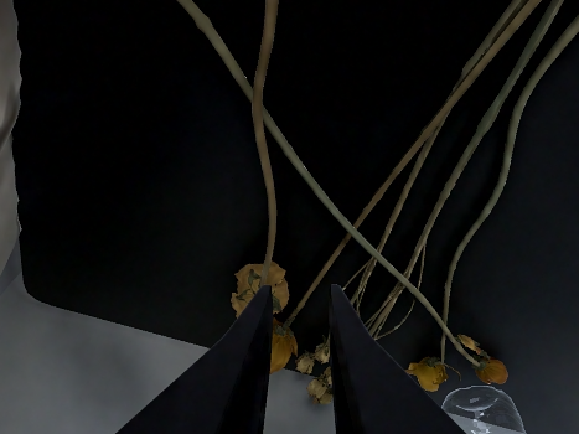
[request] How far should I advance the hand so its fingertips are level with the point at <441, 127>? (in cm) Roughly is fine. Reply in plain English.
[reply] For the fingertips to be even with the point at <441, 127>, the arm must advance 9 cm.
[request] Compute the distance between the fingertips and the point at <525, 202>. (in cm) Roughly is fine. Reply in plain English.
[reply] The distance separating the point at <525, 202> from the fingertips is 15 cm.
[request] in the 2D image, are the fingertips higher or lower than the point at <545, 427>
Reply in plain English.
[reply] The fingertips are higher in the 2D image.
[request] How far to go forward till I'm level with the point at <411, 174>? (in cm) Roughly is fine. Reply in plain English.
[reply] The approach-axis offset between the TCP and the point at <411, 174> is 9 cm.
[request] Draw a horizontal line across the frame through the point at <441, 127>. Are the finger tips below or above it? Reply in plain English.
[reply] In the frame, the finger tips are below the point at <441, 127>.
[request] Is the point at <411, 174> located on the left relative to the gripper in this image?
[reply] no
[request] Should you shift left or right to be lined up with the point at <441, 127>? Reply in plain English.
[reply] For alignment with the point at <441, 127>, the direction of travel is right.
